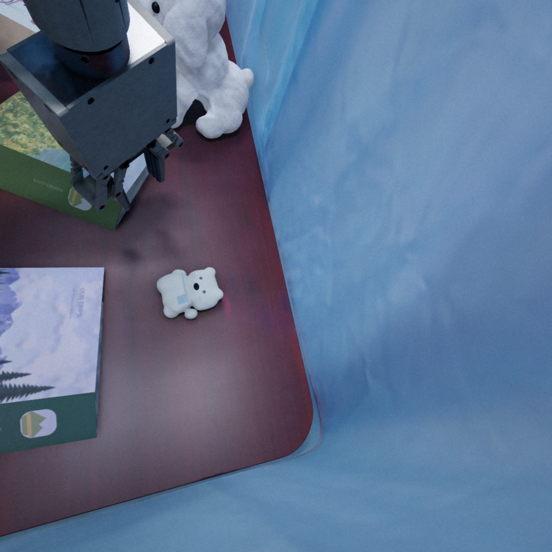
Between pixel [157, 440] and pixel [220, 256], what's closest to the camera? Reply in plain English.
It looks like pixel [157, 440] is nearer.

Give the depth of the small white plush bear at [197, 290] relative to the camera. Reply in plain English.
Somewhere near 15 inches.

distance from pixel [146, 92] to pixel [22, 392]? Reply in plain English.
Best guess: 11 inches.

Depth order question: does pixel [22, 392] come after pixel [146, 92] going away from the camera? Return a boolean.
true

